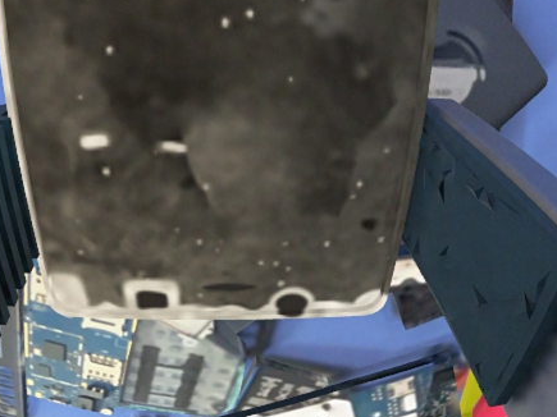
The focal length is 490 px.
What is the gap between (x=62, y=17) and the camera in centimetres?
5.6

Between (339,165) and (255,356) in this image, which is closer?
(339,165)

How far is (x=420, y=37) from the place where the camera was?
0.06 metres

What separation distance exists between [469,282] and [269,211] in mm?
32

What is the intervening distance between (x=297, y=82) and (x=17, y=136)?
4.1cm

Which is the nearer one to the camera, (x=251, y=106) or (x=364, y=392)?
(x=251, y=106)

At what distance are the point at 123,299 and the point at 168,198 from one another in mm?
22

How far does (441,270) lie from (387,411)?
0.486 feet

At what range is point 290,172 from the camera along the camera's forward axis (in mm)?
72

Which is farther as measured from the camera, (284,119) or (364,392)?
(364,392)

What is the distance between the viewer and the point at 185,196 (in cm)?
7.2

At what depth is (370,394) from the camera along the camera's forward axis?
185 millimetres

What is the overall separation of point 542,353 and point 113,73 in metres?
0.06

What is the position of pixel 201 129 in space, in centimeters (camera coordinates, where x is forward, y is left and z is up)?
(6.7, 1.1, 1.1)

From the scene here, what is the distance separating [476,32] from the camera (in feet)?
0.39

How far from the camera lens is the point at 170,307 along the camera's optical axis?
0.08 metres

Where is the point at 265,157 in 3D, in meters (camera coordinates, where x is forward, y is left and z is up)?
(0.070, 0.002, 0.007)

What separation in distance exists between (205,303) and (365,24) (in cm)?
5.2

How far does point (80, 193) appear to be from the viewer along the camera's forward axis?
7.0cm

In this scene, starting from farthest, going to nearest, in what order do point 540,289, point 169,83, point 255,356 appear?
point 255,356, point 169,83, point 540,289

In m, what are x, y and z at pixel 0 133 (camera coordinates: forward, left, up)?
(0.058, 0.037, 0.010)

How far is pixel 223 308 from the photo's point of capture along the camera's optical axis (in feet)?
0.28

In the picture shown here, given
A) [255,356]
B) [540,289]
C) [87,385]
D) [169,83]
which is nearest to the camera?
[540,289]
